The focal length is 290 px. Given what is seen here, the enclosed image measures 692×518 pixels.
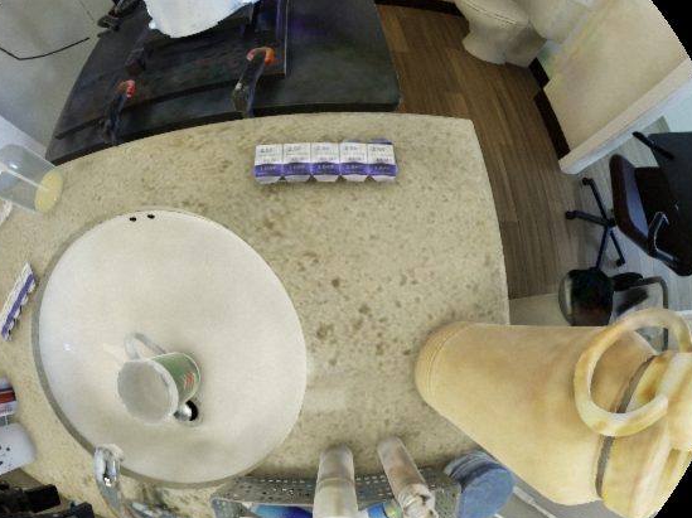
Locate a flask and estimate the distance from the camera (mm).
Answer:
(585,419), 61 mm

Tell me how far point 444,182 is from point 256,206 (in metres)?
0.205

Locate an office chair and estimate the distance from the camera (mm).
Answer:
(644,195), 831 mm

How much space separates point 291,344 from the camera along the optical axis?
344mm

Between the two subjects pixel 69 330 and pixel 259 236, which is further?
pixel 69 330

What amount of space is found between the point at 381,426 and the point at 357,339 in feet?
0.308

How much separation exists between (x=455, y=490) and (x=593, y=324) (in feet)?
2.042

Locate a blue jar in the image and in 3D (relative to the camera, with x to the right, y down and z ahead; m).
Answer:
(488, 480), at (0.141, 0.210, 0.194)

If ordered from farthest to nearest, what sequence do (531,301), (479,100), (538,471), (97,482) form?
(479,100) > (531,301) > (97,482) > (538,471)

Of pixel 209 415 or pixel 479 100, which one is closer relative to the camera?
pixel 209 415

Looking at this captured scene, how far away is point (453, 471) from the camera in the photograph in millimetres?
227

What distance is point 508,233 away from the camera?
1.221 meters

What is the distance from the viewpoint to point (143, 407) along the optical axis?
0.287 metres

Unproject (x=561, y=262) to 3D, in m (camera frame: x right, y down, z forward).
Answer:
(1.135, 0.018, 1.221)

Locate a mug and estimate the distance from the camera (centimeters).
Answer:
(172, 379), 28.9 centimeters

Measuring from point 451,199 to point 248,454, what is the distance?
0.375m

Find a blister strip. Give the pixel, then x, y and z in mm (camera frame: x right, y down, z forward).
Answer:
(319, 166), at (-26, -92, 278)

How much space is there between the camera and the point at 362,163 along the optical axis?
28.3cm

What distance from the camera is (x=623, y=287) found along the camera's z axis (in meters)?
0.524

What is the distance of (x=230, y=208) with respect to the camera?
0.279 m

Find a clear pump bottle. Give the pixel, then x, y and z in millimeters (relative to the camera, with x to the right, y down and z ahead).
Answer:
[28, 175], at (-408, -111, 194)

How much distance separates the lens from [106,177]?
0.276m

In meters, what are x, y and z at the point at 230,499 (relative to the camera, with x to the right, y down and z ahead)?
(-0.096, 0.210, 0.173)
